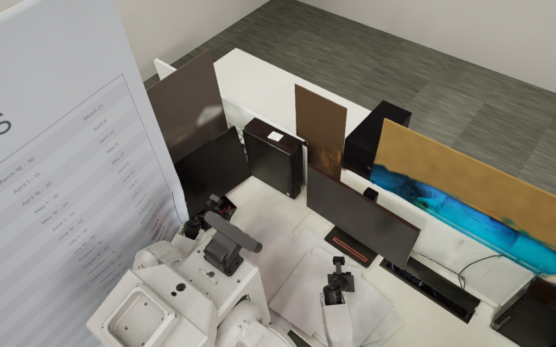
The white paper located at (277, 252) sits 176 centimeters from the camera.
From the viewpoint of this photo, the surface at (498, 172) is 120 centimeters away.
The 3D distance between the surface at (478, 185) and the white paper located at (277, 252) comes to 87 centimeters.
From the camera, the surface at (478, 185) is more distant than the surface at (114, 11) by 43 centimeters.
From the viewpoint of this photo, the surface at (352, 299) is 159 centimeters away.
